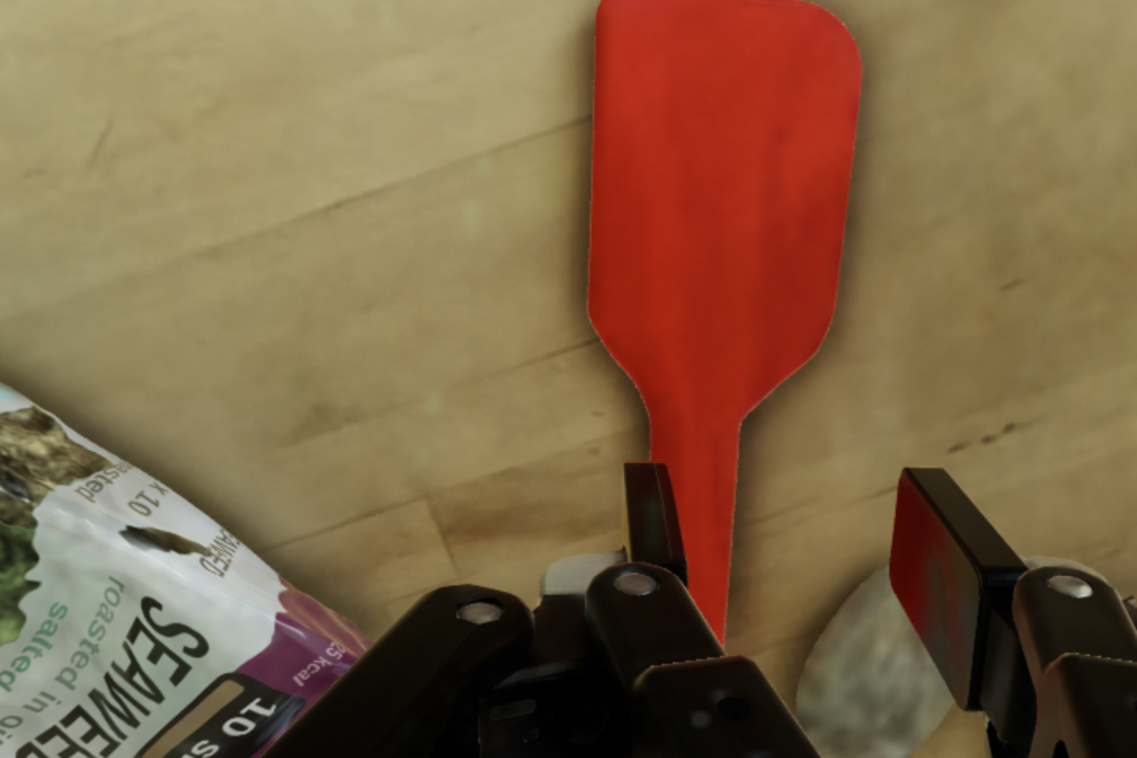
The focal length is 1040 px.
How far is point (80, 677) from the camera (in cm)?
20.6
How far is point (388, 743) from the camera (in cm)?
9.4
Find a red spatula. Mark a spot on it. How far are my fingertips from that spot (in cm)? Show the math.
Where the fingertips would meet: pixel (778, 514), depth ≈ 17.0 cm
Red spatula: pixel (737, 96), depth ≈ 21.2 cm
Forward = object depth - fingertip depth = 21.2 - 17.0 = 4.2 cm
Right of the fingertips ≈ -0.2 cm
Down from the fingertips ≈ -8.1 cm
Distance = √(forward² + right² + down²) = √(4.2² + (-0.2)² + (-8.1)²) = 9.1 cm
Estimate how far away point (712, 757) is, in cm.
8.7
